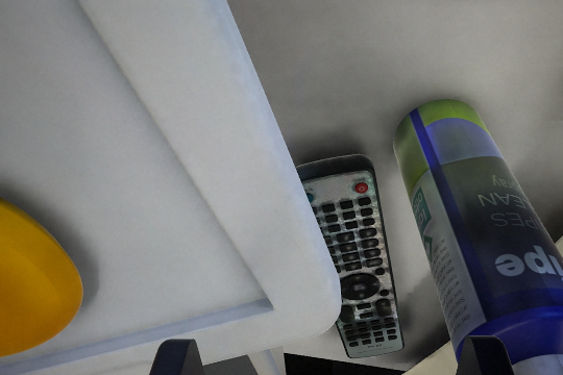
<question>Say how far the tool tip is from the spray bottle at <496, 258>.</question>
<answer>8.7 cm</answer>
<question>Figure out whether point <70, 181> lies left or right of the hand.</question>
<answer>left</answer>
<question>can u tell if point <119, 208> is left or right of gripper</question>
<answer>left</answer>
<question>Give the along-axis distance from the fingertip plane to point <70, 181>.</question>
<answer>3.6 cm</answer>
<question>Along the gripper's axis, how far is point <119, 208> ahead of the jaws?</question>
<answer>3.8 cm</answer>
